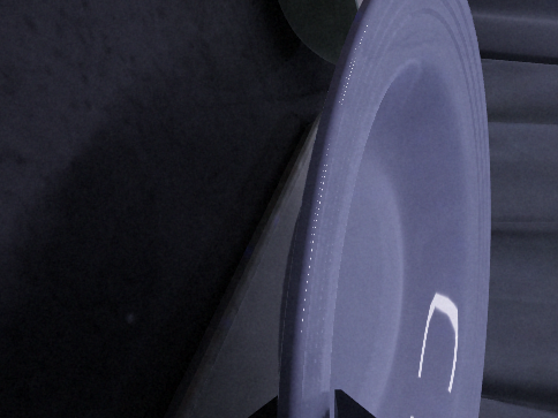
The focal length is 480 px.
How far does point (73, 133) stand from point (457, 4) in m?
0.137

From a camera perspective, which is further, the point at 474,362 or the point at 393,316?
the point at 474,362

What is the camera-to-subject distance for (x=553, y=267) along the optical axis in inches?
19.81

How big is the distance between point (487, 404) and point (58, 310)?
1.307 feet

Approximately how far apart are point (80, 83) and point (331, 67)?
22.8cm

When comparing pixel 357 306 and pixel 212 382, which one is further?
pixel 212 382

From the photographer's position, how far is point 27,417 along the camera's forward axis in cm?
15.3

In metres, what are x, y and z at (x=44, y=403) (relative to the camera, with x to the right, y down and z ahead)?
(-0.075, 0.063, 0.158)

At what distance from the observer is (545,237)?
1.747 feet

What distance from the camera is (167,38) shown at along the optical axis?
8.07 inches

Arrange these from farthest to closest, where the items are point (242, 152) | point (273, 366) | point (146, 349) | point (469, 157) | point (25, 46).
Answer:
point (273, 366)
point (242, 152)
point (469, 157)
point (146, 349)
point (25, 46)

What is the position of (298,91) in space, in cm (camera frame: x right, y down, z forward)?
(1.3, -7.6, 31.1)

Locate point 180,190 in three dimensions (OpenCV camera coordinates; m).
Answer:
(-0.043, -0.008, 0.214)

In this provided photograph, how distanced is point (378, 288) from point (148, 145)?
0.108 m

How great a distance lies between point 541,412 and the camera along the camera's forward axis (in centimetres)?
40.1

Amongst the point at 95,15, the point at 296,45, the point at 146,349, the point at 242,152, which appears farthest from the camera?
the point at 296,45

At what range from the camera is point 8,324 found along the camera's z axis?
0.485 ft

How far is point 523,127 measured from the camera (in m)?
0.644

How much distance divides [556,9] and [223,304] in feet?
3.114

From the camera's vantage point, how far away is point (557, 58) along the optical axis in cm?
75.8

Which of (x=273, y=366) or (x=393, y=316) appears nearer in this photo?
(x=393, y=316)

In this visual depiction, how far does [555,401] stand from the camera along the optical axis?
1.426 feet

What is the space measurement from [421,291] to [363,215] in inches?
3.35
